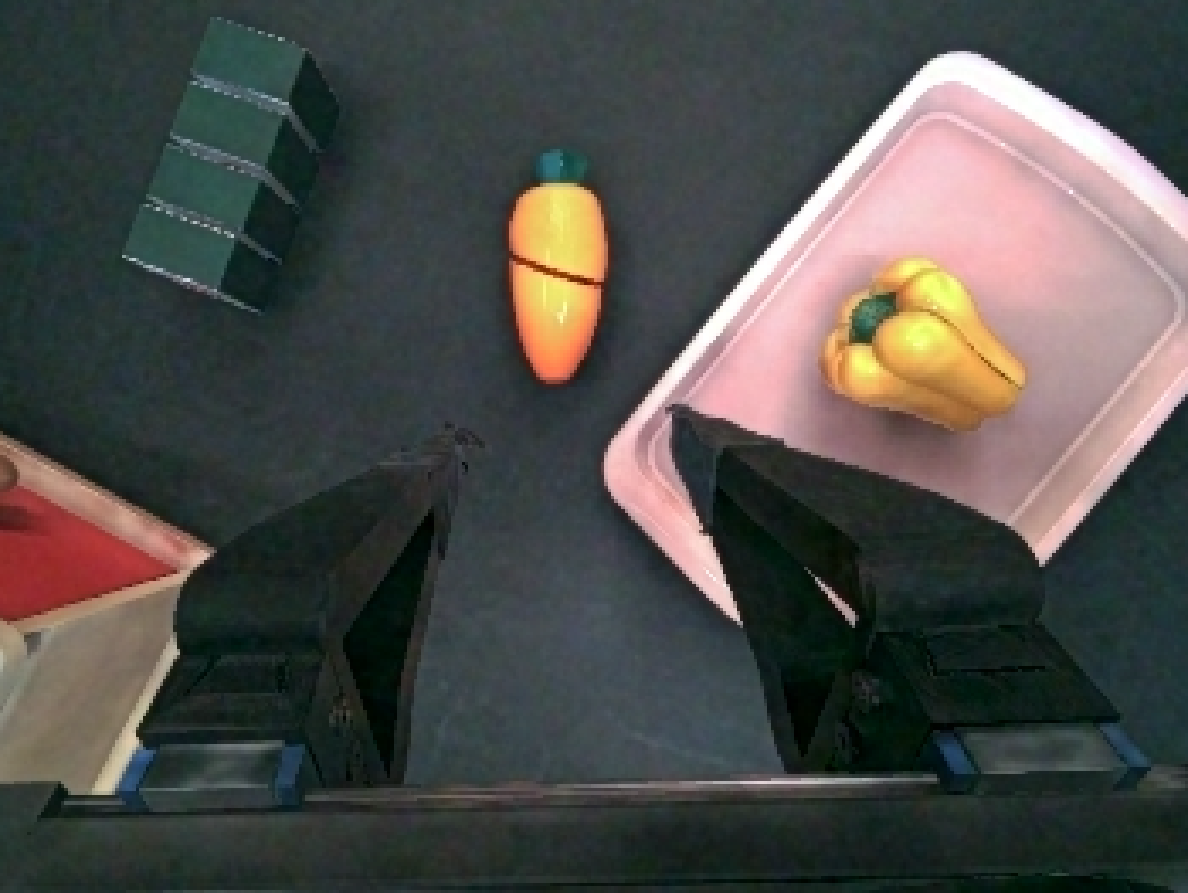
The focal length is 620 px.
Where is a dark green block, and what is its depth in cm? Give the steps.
Pixel: (184, 246)
Endpoints: (191, 287), (213, 227)
Size in pixels = sqrt((213 - 191)**2 + (287 - 227)**2) = 64 px
Physical size ~ 2.3 cm
Depth = focal length * physical size / size in pixels = 620 * 2.3 / 64 = 22.3 cm
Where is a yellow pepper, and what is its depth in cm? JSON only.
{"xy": [945, 293], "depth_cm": 19.0}
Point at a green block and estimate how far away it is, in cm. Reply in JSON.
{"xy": [280, 140], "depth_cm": 22.0}
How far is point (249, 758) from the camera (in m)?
0.066
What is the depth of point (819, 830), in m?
0.059
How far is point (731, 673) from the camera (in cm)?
24.2
